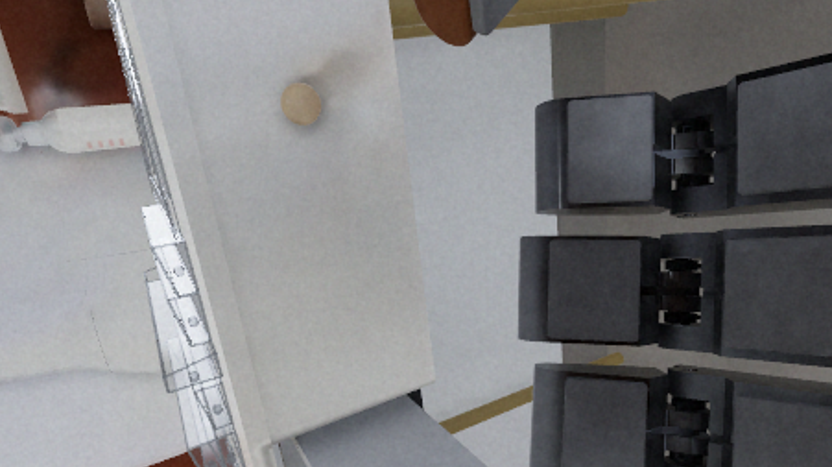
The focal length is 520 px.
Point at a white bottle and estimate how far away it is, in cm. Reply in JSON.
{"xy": [82, 130], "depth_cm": 48.9}
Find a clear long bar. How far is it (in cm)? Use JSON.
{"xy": [174, 251], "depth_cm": 31.3}
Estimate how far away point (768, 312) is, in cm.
11.8
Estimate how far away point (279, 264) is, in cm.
29.5
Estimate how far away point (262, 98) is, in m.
0.272
